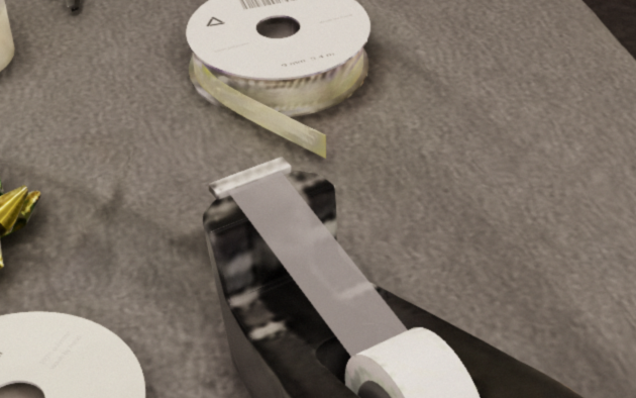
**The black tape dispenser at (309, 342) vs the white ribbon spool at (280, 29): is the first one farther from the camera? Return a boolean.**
false

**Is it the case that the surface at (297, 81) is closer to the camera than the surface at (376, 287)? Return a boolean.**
false

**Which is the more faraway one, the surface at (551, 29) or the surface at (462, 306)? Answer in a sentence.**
The surface at (551, 29) is the farther one.

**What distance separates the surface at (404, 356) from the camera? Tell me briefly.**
Somewhere near 312 millimeters.

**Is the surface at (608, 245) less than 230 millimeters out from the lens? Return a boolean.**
false

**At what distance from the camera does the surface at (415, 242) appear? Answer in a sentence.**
The surface at (415, 242) sits about 450 millimeters away.

